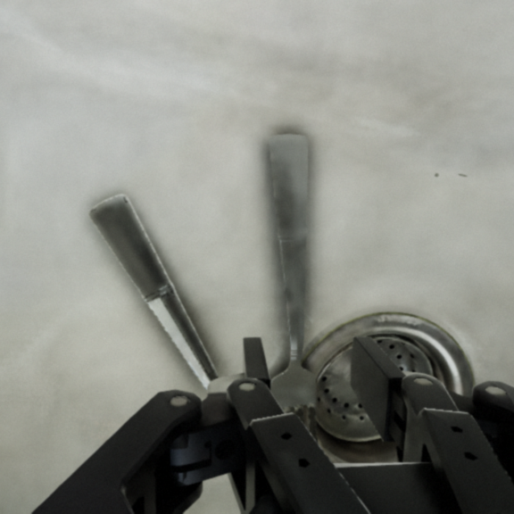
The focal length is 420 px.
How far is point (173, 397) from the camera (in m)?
0.110
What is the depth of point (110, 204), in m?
0.206
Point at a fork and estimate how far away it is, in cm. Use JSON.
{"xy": [291, 189], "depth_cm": 21.1}
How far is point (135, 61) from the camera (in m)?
0.195
